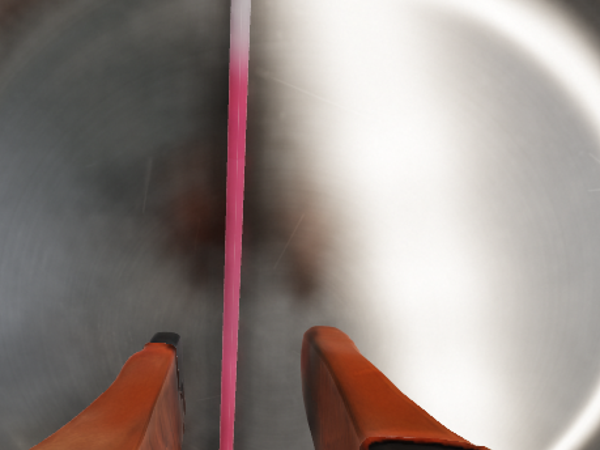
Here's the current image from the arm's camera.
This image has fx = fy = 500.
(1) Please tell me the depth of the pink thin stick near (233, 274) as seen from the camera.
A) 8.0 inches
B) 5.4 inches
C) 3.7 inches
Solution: B
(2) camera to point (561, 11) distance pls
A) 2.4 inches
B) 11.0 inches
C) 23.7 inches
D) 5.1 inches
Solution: D
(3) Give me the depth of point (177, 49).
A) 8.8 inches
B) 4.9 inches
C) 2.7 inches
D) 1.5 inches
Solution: B
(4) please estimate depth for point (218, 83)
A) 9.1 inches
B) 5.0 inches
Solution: B
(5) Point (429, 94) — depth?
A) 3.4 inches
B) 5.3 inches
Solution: B
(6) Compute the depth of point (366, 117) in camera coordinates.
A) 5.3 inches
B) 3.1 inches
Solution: A
